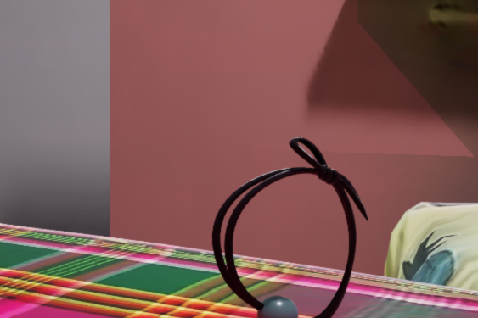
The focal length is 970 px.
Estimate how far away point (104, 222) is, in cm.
213.2
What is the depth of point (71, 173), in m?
2.117
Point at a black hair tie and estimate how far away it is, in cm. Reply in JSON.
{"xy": [274, 317], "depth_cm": 30.7}
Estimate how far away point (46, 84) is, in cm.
208.8
